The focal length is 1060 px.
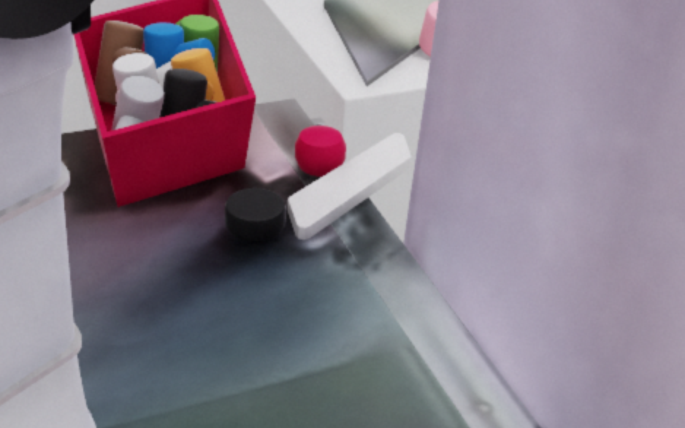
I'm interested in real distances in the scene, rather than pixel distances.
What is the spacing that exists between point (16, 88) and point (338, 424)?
39.9 cm

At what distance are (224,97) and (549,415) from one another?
409 millimetres

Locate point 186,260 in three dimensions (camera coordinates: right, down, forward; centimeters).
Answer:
(-11.3, 3.4, 77.6)

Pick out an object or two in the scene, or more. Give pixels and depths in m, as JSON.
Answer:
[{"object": "long white block", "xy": [332, 186], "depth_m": 0.842}, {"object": "short black cylinder", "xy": [263, 208], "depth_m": 0.798}, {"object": "flat rectangular panel", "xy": [379, 41], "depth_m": 1.108}]

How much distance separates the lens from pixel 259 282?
2.494 feet

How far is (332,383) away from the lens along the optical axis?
0.681 metres

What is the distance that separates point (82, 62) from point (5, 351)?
545 mm

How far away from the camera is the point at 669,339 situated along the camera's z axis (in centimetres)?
52.4

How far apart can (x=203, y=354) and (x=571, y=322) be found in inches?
9.58

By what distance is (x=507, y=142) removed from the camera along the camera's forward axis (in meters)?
0.645

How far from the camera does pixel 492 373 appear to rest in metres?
0.695

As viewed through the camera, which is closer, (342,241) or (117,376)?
(117,376)

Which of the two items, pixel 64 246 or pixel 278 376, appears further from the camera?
pixel 278 376

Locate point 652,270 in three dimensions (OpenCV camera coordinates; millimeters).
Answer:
(157, 29, 529)

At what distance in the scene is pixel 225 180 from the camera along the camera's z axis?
2.835 ft

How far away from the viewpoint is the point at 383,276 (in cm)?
77.3

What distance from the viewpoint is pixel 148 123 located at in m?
0.791

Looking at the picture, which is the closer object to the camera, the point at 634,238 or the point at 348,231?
the point at 634,238
